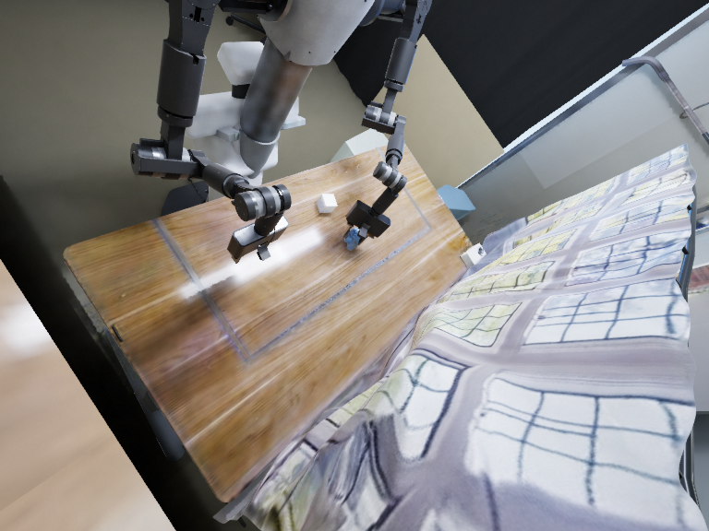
Prompt: what is distance between the spot at [42, 134] and the spot at [195, 332]
Use millimetres. Leave out the unit.
Response: 1595

Prompt: How far is the spot at [330, 18] from the spot at [414, 236]? Use millimetres. Leave out the unit.
Response: 879

Prompt: how far away is the spot at [330, 18] from the camera in this shot
Use millimetres. Leave out the unit.
Response: 883

Prompt: Let me know the depth of the spot at [414, 236]. Use millimetres. Leave out the unit.
Response: 1509

